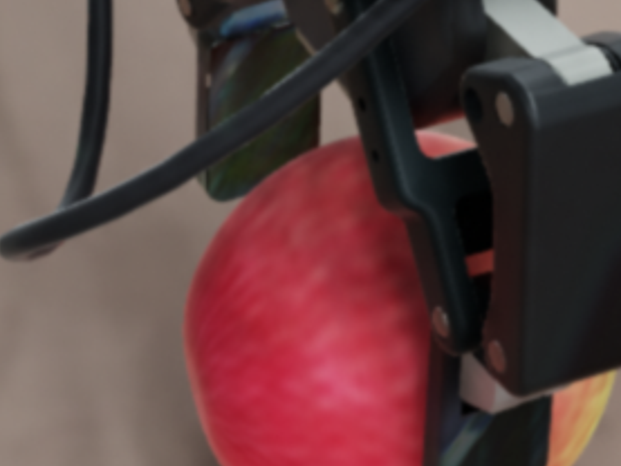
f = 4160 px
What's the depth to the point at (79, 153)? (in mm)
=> 775 mm
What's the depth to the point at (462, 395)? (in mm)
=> 705 mm
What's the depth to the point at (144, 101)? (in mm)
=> 876 mm
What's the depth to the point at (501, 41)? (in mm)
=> 664 mm
